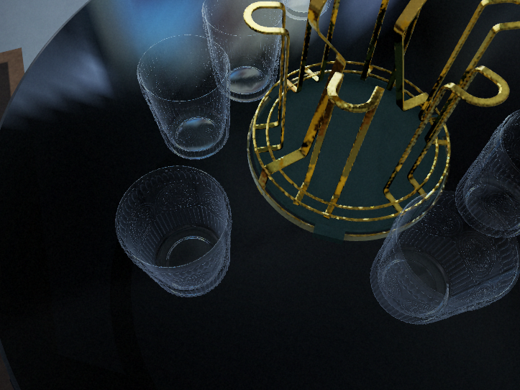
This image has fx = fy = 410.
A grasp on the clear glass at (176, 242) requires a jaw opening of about 4 inches.
